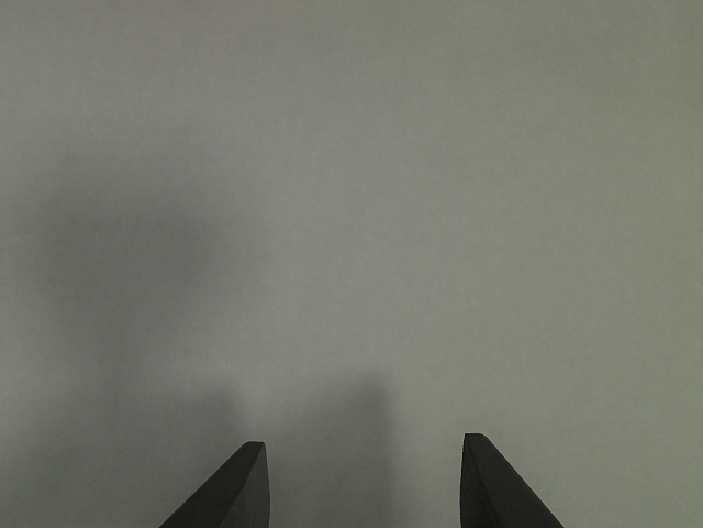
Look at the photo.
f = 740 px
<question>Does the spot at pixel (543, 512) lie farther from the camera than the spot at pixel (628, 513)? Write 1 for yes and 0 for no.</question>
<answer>0</answer>
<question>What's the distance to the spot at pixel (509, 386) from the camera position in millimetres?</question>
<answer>161 mm.</answer>
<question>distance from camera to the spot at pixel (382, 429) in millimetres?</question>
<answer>161 mm.</answer>
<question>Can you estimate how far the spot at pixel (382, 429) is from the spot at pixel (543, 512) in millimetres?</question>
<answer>80 mm.</answer>
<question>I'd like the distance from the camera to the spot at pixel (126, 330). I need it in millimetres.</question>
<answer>168 mm.</answer>
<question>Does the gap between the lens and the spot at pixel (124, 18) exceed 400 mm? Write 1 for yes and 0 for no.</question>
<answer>0</answer>
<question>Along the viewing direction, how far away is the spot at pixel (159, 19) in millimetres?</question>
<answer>179 mm.</answer>
